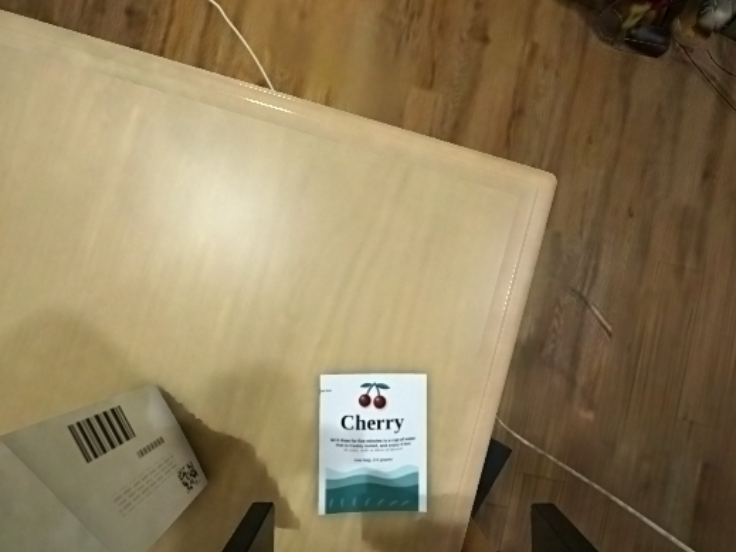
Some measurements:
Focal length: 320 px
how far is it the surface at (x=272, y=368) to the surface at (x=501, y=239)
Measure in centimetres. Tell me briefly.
The distance is about 16.7 centimetres.
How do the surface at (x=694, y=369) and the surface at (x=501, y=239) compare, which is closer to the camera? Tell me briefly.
The closer one is the surface at (x=501, y=239).
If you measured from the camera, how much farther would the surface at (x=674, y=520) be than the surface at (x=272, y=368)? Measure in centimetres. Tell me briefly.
Approximately 68.6 centimetres.
